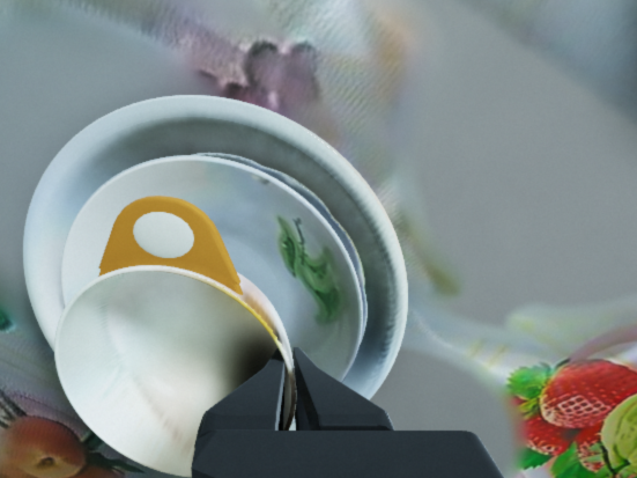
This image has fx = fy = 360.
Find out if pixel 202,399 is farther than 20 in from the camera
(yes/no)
No.

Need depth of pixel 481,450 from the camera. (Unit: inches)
3.4 in.

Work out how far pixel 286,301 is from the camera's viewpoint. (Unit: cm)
20.3 cm.

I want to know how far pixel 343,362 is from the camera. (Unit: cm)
19.0 cm.

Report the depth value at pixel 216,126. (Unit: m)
0.161 m.

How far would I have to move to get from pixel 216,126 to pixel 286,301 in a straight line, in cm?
9.9 cm.

